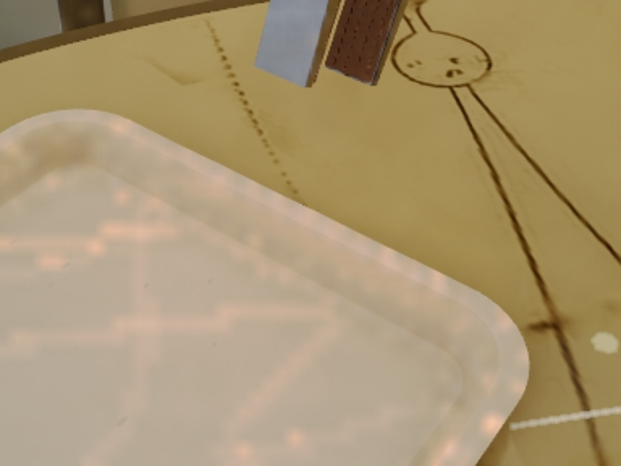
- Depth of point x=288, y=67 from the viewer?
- 32.8 cm
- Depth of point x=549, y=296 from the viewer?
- 36.5 cm
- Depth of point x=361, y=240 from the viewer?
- 35.6 cm
